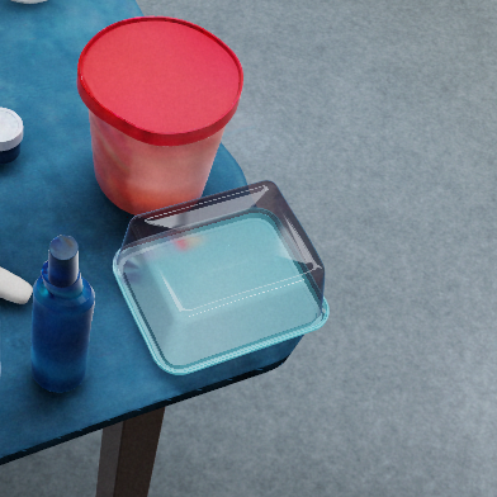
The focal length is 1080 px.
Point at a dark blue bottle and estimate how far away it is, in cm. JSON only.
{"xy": [51, 361], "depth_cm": 71.7}
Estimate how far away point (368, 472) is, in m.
1.600
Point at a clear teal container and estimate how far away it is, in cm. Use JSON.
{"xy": [190, 270], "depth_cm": 75.7}
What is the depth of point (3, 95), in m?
0.901
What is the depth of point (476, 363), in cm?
174.3
